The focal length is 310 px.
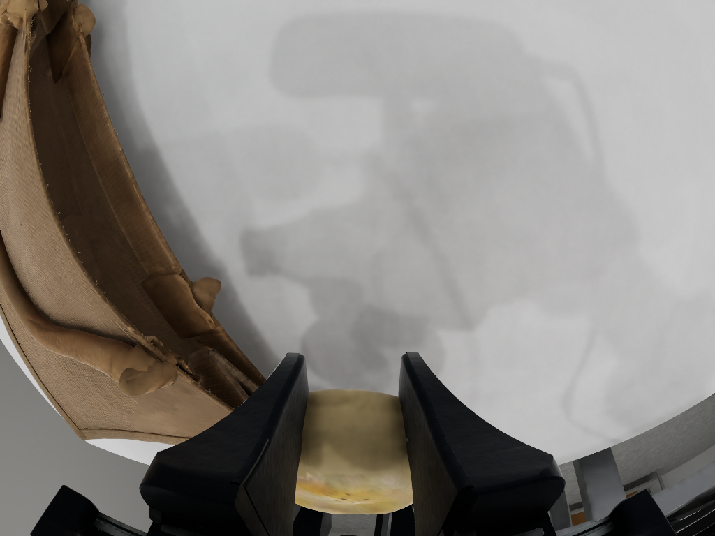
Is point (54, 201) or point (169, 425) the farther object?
point (169, 425)

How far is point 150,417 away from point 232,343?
10.4 cm

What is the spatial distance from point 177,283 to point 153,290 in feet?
0.08

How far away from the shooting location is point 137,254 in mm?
126

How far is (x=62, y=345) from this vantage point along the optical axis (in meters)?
0.11

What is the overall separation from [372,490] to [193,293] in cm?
11.0

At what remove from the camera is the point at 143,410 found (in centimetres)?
16.1

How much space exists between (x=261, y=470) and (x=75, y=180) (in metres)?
0.17

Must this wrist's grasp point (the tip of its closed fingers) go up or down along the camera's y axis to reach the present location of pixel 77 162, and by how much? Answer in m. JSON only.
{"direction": "up", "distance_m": 0.094}

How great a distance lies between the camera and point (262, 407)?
72mm

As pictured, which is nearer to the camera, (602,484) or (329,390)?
(329,390)

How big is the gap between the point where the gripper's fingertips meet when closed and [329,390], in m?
0.01

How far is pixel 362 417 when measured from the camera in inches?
3.78

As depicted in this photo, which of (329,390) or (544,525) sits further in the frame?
(329,390)

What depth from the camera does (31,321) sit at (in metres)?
0.12

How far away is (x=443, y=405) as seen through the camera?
0.243ft

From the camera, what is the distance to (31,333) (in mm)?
114

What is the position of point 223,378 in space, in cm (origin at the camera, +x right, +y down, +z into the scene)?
(-6.7, 5.5, 14.0)

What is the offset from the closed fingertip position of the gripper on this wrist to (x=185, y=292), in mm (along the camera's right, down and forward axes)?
(-77, -29, 16)

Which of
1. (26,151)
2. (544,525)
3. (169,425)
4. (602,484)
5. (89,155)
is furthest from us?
(602,484)

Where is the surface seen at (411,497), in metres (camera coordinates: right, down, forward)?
(0.020, 0.084, 0.092)

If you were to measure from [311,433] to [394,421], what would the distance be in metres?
0.03

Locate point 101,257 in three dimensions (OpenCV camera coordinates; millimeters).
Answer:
(-148, -6, 139)

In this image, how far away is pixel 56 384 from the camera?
174 millimetres

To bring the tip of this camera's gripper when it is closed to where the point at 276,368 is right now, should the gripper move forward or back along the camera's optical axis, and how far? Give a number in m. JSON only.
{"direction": "back", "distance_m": 0.018}

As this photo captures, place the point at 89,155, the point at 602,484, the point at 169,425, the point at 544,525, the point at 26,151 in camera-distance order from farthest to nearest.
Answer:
the point at 602,484 → the point at 169,425 → the point at 89,155 → the point at 26,151 → the point at 544,525
